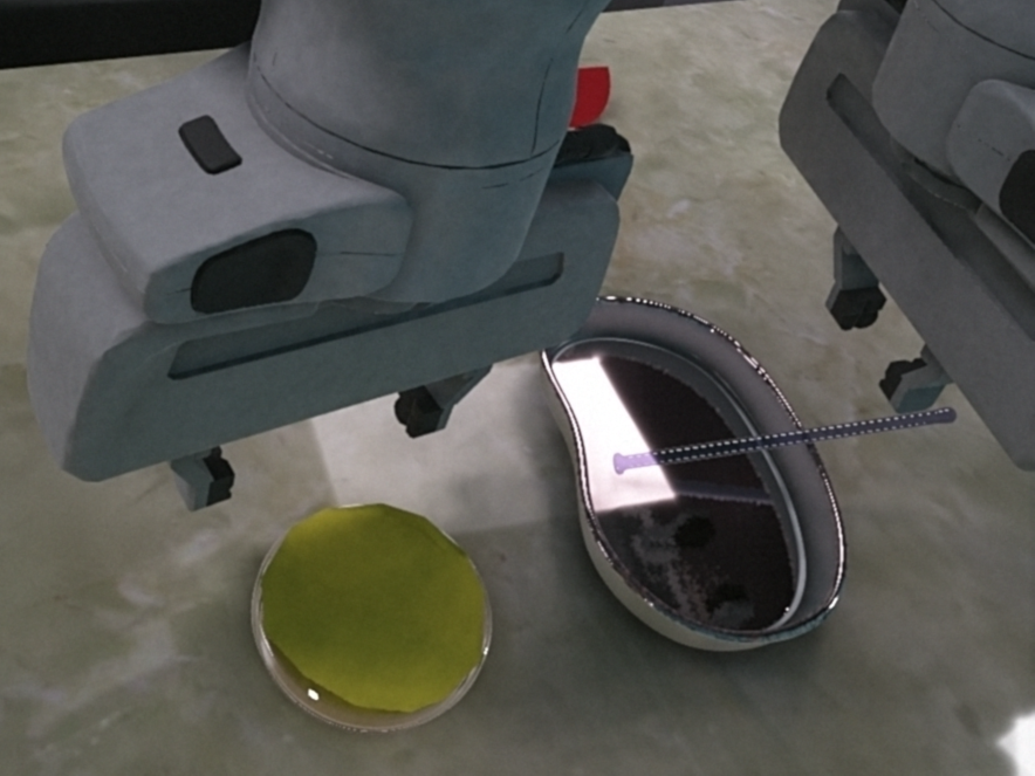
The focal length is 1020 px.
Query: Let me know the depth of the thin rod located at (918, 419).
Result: 486 mm
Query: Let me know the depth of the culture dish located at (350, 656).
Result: 352 mm
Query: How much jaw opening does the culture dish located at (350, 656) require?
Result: 86 mm
